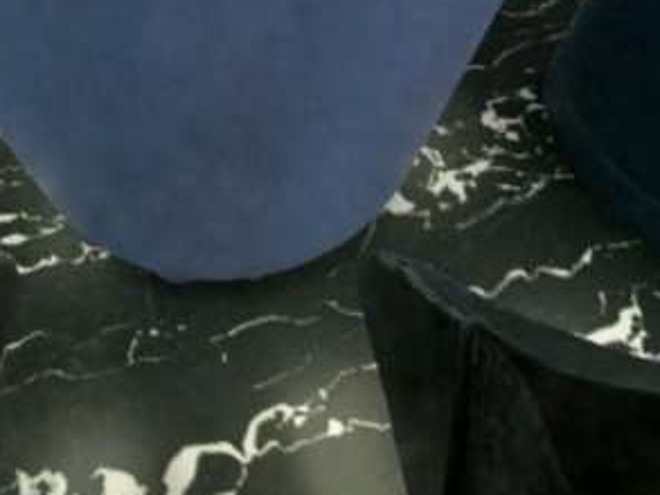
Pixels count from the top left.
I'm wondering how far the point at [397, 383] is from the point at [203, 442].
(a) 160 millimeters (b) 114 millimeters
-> (a) 160 millimeters
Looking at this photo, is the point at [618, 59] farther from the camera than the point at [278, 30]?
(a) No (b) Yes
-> (b) Yes
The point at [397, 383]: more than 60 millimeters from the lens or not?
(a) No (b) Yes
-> (b) Yes
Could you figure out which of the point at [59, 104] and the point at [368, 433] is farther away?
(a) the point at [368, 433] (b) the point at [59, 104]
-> (a) the point at [368, 433]
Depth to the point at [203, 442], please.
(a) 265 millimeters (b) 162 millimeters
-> (a) 265 millimeters
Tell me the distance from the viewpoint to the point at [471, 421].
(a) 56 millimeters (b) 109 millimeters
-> (b) 109 millimeters
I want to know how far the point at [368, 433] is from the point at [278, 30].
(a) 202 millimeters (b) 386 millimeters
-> (a) 202 millimeters
